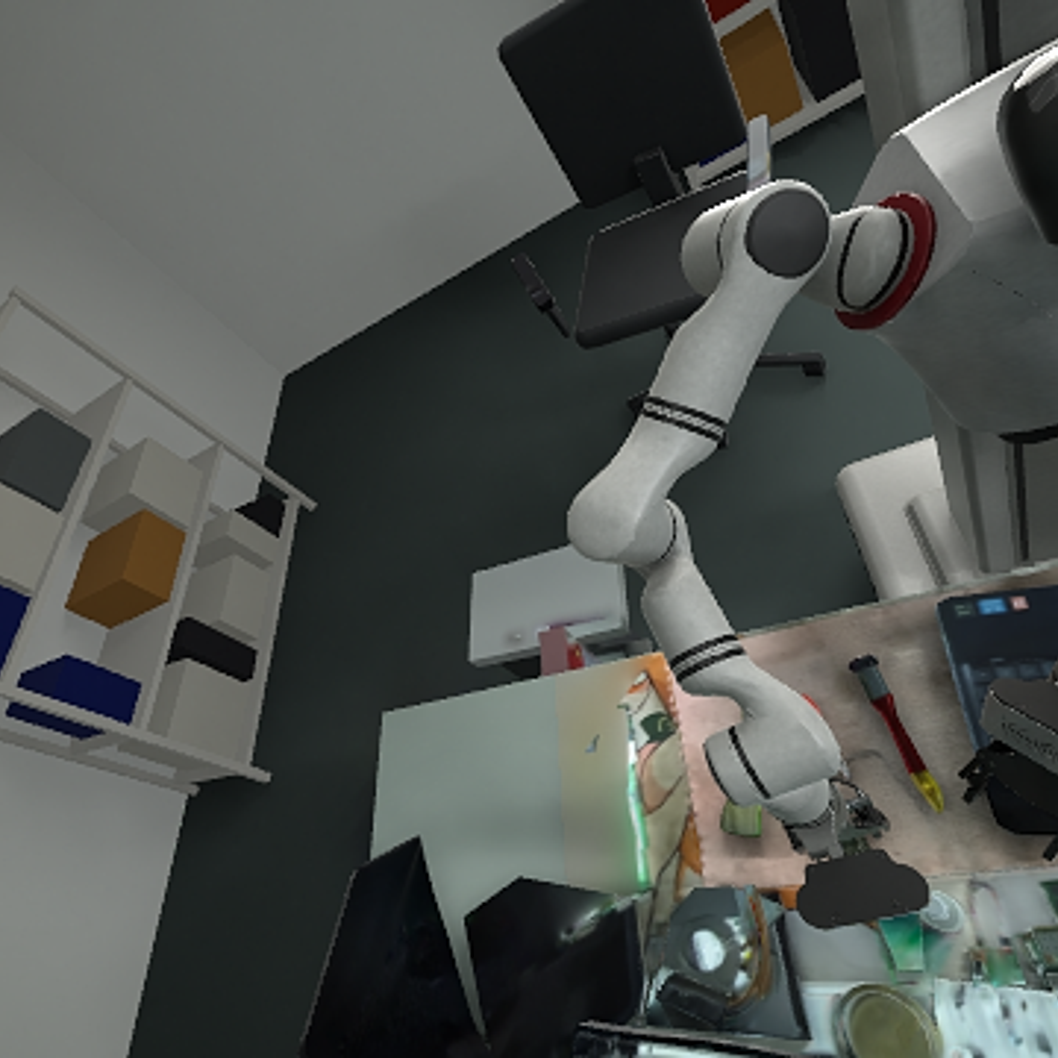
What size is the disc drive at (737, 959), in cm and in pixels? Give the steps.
Real span ≈ 13.8 cm
Edges: (661, 952), (795, 965)
Span in pixels = √((795 − 661)² + (965 − 952)²) = 135 px
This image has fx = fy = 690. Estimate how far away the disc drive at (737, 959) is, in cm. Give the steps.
Depth = focal length × real span / span in pixels = 690 × 13.8 / 135 = 70.5 cm
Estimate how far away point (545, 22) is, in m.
1.61
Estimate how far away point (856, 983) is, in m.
0.69
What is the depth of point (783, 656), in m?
0.88
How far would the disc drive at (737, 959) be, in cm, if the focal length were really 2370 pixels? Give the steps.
Depth = focal length × real span / span in pixels = 2370 × 13.8 / 135 = 242.3 cm
